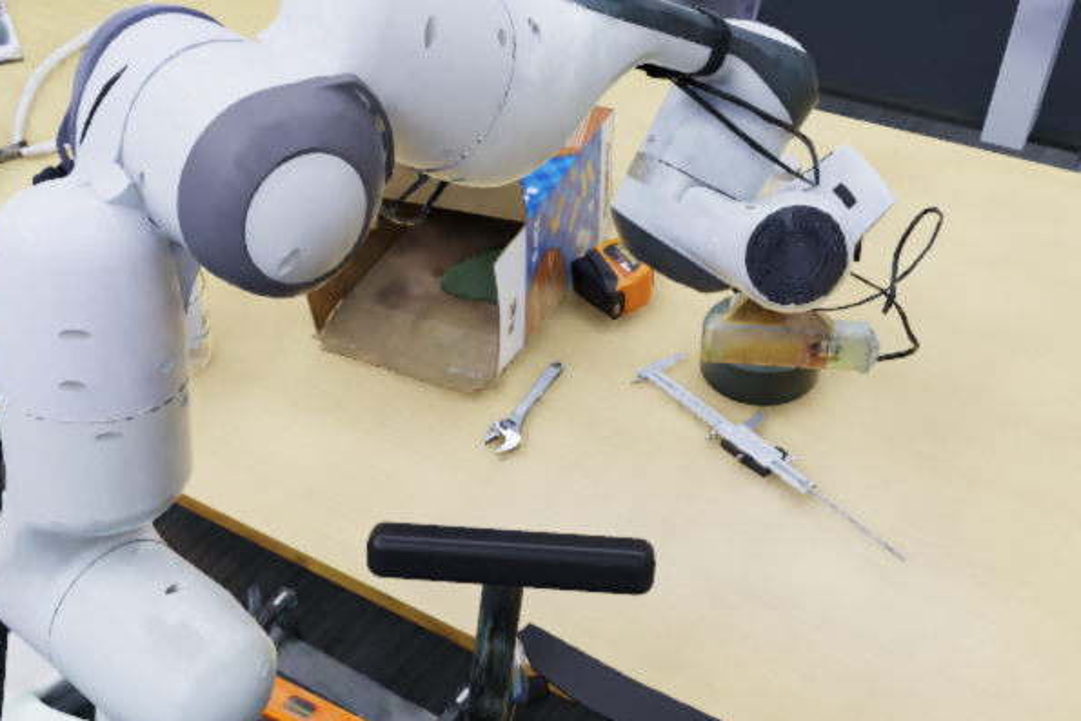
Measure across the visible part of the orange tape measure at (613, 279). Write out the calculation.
True span ≈ 8.8 cm
Edges: (585, 254), (643, 306)
Apparent span = √((643 − 585)² + (306 − 254)²) = 78 px
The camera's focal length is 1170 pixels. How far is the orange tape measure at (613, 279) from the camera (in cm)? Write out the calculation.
Distance from the camera = focal length × true span ÷ apparent span = 1170 × 8.8 ÷ 78 = 132.0 cm
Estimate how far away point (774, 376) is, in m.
1.18
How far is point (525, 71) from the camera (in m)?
0.67
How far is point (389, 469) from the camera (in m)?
1.22
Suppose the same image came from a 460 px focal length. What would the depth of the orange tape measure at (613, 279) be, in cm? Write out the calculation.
Distance from the camera = focal length × true span ÷ apparent span = 460 × 8.8 ÷ 78 = 51.9 cm
